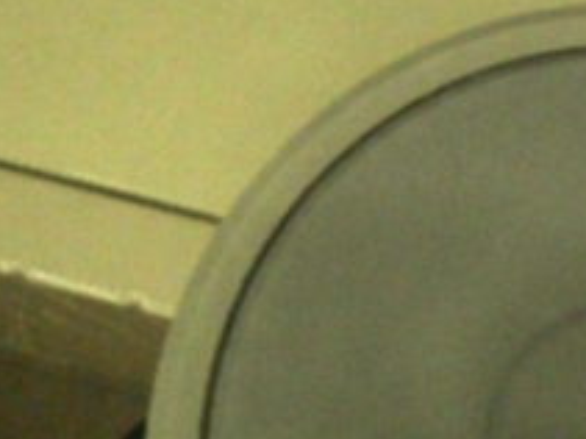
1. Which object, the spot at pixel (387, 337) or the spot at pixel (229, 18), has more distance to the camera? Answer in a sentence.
I think the spot at pixel (229, 18).
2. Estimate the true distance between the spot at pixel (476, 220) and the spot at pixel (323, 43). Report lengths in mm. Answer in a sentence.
That's roughly 115 millimetres.
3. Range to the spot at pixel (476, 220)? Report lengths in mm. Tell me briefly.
Estimated at 82 millimetres.
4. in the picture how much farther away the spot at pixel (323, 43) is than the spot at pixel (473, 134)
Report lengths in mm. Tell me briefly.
About 108 millimetres.
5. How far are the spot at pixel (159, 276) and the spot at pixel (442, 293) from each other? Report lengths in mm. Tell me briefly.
Just about 111 millimetres.
